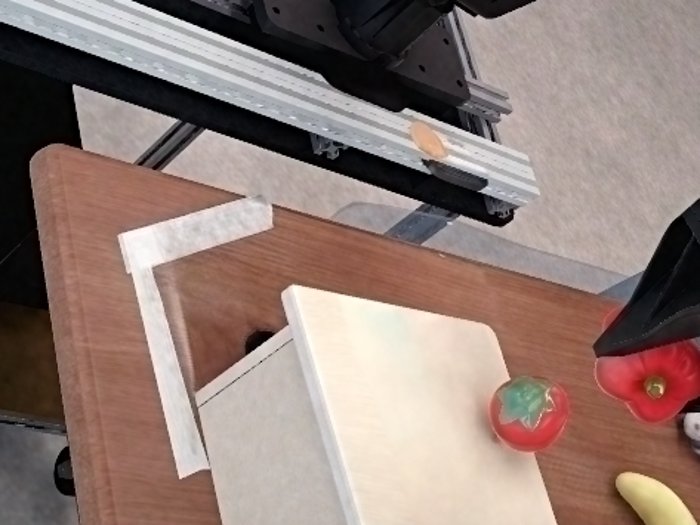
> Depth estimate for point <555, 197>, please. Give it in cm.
261.0 centimeters
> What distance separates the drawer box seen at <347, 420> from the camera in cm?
69.4 centimeters
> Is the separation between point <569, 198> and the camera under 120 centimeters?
no
